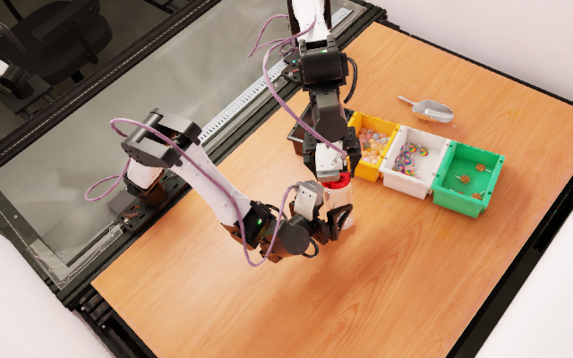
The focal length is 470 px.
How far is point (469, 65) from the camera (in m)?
1.32
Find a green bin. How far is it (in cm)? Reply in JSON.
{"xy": [454, 164], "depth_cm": 114.1}
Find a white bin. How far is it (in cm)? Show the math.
Location: (431, 167)
Edges: (401, 191), (424, 131)
Size in pixels = √((424 − 401)² + (191 − 131)²) = 64 px
True size ≈ 16.3 cm
Distance = focal length × true size ÷ size in pixels = 470 × 16.3 ÷ 64 = 119.7 cm
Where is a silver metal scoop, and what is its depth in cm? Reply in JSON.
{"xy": [431, 107], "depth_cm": 123.1}
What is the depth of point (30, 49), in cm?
211.4
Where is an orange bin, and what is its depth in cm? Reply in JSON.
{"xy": [355, 119], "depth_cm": 117.8}
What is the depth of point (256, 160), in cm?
123.8
